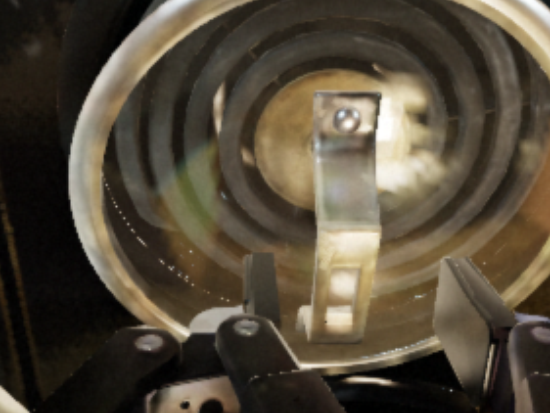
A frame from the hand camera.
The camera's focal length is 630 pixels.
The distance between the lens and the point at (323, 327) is 19.5 cm.
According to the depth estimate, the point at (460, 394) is 29.1 cm from the camera.
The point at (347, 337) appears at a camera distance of 19.9 cm.
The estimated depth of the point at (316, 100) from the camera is 18.2 cm.
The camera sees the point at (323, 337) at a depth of 19.8 cm.
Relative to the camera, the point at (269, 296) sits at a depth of 14.0 cm.
